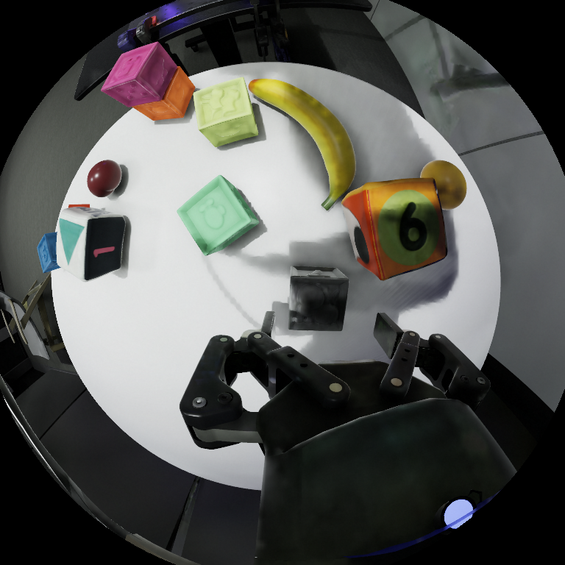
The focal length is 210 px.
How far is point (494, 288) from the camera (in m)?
0.233
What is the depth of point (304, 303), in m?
0.191
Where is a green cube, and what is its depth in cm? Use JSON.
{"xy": [208, 221], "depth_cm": 17.5}
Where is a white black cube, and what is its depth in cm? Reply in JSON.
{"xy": [97, 233], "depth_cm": 17.1}
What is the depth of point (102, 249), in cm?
18.8
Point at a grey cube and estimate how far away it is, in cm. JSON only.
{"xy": [313, 293], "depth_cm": 18.7}
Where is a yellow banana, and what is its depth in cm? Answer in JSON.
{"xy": [283, 97], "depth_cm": 15.6}
